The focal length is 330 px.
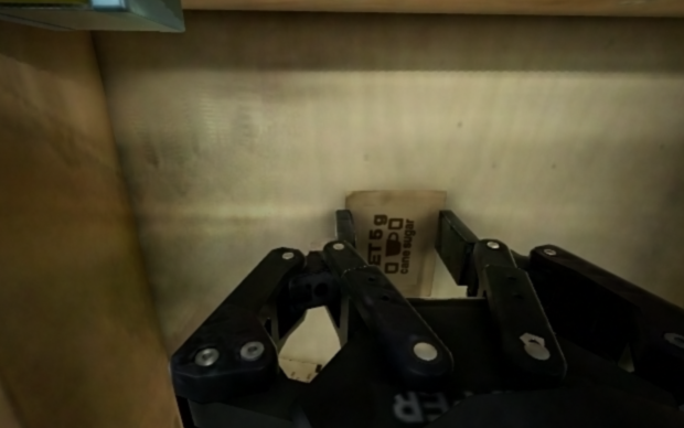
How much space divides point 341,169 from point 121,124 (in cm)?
10.2

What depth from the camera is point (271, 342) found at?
81mm

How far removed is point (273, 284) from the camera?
0.102m

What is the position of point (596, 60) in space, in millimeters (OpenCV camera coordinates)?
(112, -68, 147)

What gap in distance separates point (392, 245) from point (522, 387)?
10.5cm

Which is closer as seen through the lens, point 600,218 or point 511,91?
point 511,91

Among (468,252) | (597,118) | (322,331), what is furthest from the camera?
(322,331)

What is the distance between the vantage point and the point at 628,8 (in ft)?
0.418

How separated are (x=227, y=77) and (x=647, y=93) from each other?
190 millimetres

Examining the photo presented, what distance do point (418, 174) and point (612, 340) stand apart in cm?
9.6

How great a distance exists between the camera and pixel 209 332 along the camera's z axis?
3.25 inches

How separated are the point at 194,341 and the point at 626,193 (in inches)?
8.14

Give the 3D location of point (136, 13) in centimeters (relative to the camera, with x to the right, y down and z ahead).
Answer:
(-4.8, -4.6, 7.7)

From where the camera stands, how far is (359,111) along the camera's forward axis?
0.497 feet

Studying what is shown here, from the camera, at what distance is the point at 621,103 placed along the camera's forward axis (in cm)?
15.5

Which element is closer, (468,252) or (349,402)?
(349,402)

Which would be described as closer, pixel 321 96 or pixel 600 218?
pixel 321 96

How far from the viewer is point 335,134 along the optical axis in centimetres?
15.5

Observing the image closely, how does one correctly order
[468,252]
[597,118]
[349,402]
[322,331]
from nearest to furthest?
[349,402], [468,252], [597,118], [322,331]

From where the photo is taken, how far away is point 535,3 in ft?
0.399

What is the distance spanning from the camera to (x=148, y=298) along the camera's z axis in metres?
0.178

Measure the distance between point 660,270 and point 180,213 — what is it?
264 mm

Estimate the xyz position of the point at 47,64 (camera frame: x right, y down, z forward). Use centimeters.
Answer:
(-10.3, -5.2, 11.5)
